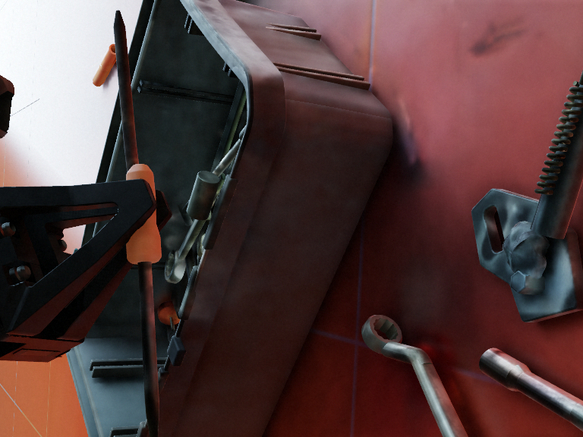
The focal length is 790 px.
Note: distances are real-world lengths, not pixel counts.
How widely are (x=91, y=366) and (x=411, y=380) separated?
0.354m

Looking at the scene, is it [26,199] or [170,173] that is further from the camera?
[170,173]

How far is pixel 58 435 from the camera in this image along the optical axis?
1274mm

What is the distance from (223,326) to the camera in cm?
55.1

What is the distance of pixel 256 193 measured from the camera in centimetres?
47.5

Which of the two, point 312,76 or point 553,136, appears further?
point 312,76

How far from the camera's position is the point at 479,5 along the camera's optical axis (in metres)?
0.452

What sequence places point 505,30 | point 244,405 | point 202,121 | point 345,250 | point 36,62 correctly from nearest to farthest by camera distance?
1. point 505,30
2. point 345,250
3. point 244,405
4. point 202,121
5. point 36,62

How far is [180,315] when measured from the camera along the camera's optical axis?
0.513 metres

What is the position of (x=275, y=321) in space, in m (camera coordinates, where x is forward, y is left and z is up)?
(0.570, 0.011, -0.074)

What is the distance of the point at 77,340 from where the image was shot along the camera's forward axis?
377 mm

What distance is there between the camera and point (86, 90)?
1230 millimetres

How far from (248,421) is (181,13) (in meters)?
0.324

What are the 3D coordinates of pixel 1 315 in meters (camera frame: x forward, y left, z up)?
(0.323, 0.119, -0.040)

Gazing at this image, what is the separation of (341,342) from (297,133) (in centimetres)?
16.4

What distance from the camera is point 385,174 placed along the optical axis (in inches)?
20.58

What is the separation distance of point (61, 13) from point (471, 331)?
1186mm
